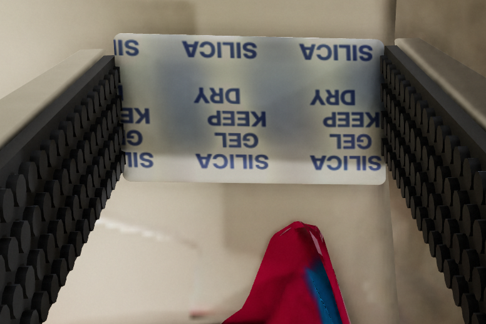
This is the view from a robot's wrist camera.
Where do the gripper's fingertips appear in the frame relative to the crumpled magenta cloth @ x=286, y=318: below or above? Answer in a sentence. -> In the frame, the gripper's fingertips are above the crumpled magenta cloth @ x=286, y=318.
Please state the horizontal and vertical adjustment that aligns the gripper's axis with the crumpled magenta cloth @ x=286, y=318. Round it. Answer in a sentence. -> Move the gripper 1 cm to the right and 5 cm down.
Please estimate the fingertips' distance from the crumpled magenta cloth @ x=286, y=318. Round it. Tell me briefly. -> Estimated at 6 cm.
